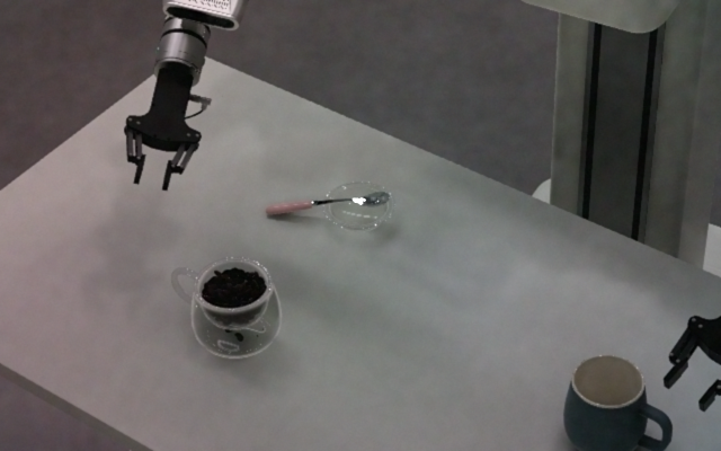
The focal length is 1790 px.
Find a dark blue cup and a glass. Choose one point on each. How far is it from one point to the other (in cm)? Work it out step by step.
Dark blue cup: at (614, 385), depth ≈ 197.9 cm
Glass: at (260, 333), depth ≈ 205.8 cm
Gap in the image plane ≈ 39.9 cm
Depth gap = 205.8 - 197.9 = 7.9 cm
Total distance = √(gap in the image plane² + depth gap²) = √(39.9² + 7.9²) = 40.7 cm
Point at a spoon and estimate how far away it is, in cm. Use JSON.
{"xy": [371, 202], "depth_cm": 224.3}
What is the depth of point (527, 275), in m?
2.174
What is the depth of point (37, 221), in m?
2.280
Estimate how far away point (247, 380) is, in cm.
205.9
